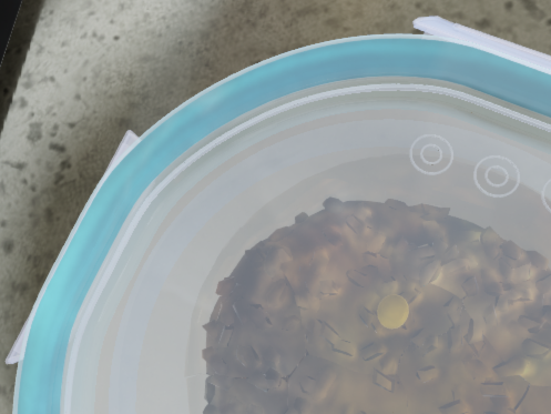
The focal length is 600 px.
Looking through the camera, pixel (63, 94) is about 241 millimetres away.
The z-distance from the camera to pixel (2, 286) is 230 millimetres.
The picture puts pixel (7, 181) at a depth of 238 millimetres.
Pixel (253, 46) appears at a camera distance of 230 millimetres.
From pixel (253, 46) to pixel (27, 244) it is 116 millimetres.
